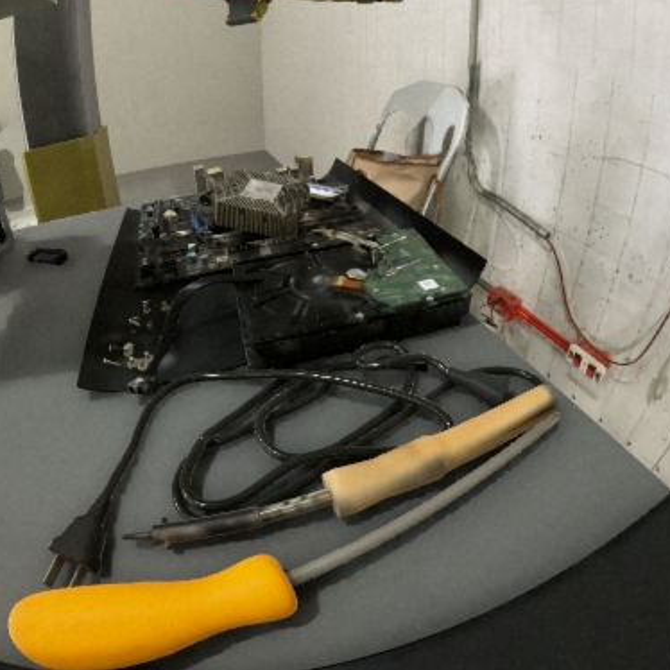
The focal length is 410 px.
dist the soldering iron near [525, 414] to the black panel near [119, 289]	30 centimeters
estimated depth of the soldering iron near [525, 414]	18 centimeters
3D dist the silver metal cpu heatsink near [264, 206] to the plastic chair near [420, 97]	104 centimeters
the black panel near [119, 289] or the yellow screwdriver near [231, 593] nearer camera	the yellow screwdriver
